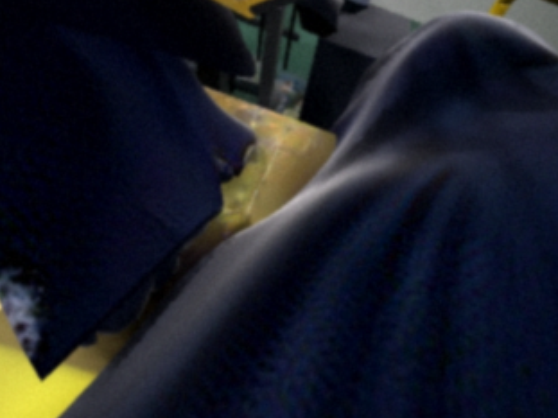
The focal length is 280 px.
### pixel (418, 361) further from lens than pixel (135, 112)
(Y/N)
N

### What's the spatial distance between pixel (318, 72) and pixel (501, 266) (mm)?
1000 millimetres

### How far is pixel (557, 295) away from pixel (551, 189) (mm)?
60 millimetres

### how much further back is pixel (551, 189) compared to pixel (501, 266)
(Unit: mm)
25 millimetres

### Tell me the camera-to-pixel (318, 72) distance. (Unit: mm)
960 millimetres

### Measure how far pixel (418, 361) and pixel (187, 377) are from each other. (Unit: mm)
79 millimetres

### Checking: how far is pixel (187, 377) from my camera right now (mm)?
100 millimetres

